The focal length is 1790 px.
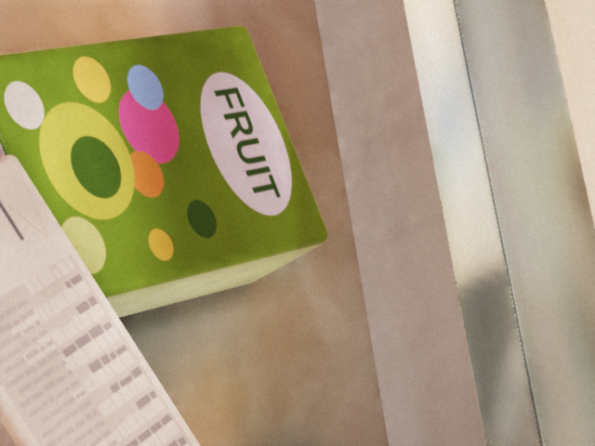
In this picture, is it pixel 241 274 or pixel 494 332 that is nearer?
pixel 494 332

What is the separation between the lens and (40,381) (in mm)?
368

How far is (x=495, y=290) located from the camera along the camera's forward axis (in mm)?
387

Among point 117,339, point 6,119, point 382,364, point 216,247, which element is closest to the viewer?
point 117,339

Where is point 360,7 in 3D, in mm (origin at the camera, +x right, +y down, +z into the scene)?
(19, -65, 543)

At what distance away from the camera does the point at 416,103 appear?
51.9 centimetres

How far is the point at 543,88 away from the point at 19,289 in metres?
0.13

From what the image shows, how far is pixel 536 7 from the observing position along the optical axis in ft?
1.40

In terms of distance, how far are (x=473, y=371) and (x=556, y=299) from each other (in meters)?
0.02

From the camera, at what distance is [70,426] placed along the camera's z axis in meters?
0.37

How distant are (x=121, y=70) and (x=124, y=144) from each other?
0.069 feet

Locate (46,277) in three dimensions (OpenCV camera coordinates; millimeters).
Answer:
(-53, 11, 378)

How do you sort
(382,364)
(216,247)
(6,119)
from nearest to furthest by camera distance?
(6,119) → (216,247) → (382,364)

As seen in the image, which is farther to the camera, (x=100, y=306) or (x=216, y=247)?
(x=216, y=247)

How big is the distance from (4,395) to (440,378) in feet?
0.56

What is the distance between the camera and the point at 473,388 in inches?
19.19

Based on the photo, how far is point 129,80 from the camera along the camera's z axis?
451 mm

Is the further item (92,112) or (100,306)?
(92,112)

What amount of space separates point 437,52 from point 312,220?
8.0 centimetres

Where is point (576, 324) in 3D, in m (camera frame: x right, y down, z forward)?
(0.061, 0.022, 0.392)

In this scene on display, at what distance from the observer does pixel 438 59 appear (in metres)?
0.41

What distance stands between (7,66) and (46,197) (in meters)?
0.03

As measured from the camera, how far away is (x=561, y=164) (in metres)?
0.41
